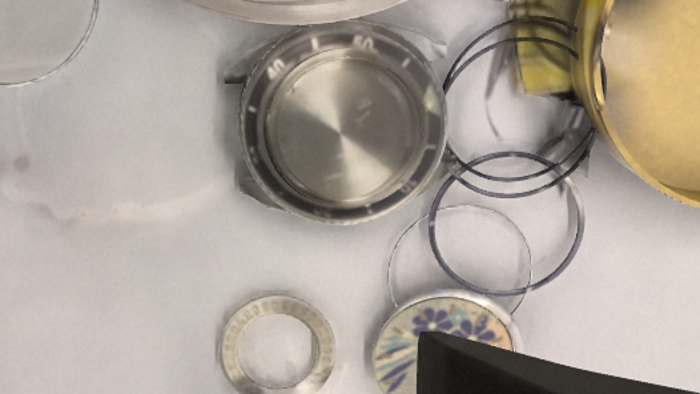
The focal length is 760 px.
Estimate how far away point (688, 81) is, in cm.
14.4
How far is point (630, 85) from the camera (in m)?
0.14
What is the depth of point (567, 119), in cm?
14.4
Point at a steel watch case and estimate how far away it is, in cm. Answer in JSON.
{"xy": [306, 123], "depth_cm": 13.6}
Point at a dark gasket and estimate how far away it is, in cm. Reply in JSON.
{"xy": [442, 189], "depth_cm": 14.8}
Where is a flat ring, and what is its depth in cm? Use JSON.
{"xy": [258, 305], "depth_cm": 15.2}
